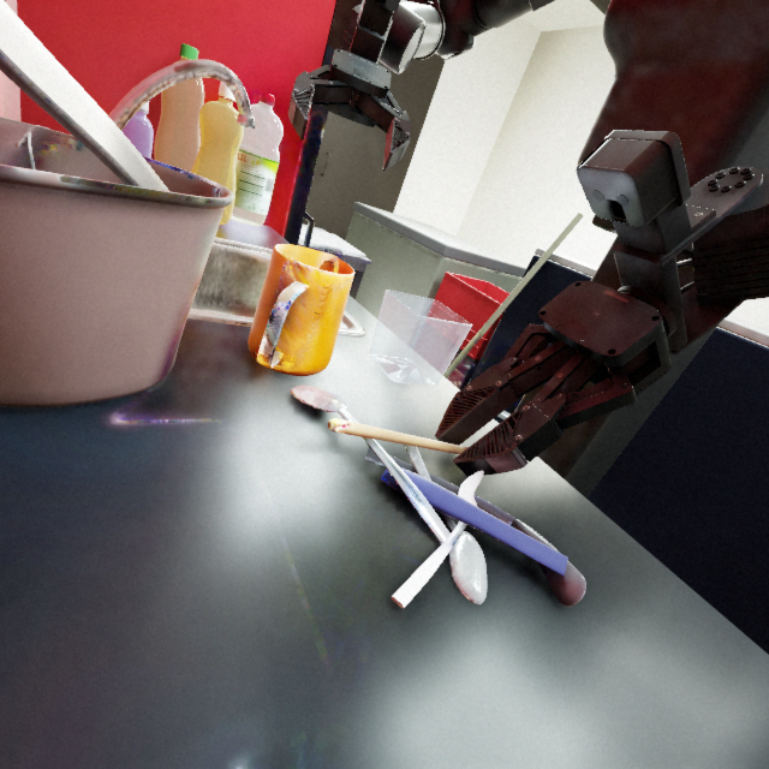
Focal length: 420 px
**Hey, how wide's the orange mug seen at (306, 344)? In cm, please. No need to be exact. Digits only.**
8

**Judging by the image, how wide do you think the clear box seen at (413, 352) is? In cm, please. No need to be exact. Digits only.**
9

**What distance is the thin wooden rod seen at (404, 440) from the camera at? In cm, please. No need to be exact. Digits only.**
31

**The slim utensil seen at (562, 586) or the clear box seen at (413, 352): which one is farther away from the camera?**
clear box

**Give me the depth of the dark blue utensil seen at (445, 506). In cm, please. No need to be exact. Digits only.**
28

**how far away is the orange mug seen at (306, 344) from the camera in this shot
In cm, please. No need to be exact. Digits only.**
37

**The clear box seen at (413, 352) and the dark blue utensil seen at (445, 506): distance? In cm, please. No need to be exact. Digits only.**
19

